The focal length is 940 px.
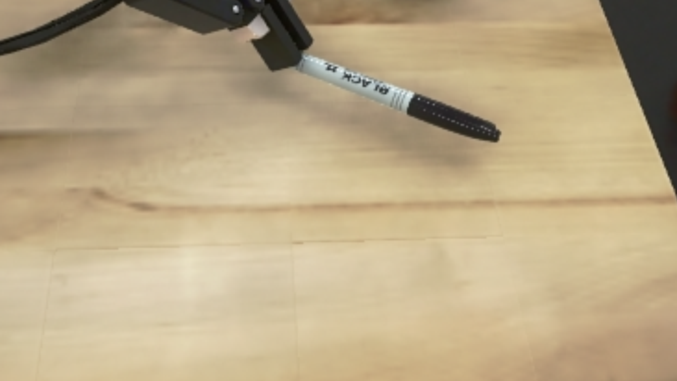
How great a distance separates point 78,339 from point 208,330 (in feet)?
0.200

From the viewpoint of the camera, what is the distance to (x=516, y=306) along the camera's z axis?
46.9 cm

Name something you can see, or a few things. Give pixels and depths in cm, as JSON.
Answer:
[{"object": "marker pen", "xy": [356, 78], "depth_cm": 51.7}]

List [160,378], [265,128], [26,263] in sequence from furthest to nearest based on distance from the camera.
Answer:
1. [265,128]
2. [26,263]
3. [160,378]

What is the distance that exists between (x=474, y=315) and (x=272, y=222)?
113 millimetres

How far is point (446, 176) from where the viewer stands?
20.38 inches

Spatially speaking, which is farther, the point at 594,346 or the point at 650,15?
the point at 650,15

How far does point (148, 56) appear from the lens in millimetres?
563

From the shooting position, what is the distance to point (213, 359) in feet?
1.444

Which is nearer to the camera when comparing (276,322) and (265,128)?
(276,322)

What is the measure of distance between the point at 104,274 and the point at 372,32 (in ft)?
0.763

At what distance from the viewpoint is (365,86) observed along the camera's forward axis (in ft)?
1.690

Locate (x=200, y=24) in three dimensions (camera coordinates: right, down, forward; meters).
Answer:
(-0.072, -0.086, 0.481)

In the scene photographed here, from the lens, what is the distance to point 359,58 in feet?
1.877

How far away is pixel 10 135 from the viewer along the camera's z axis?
0.517m

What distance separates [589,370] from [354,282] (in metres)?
0.119

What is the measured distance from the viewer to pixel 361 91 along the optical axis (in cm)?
51.7

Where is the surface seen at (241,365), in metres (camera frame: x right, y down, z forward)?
(-0.045, 0.082, 0.439)
